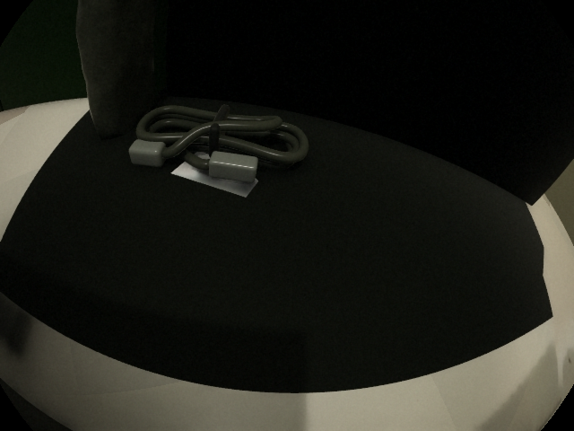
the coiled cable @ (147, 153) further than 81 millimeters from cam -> yes
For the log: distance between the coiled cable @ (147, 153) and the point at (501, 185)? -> 437 millimeters
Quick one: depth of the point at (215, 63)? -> 151 millimeters
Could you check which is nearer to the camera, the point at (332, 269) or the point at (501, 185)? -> the point at (332, 269)
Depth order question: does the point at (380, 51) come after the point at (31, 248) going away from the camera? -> yes
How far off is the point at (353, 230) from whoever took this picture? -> 121 millimeters
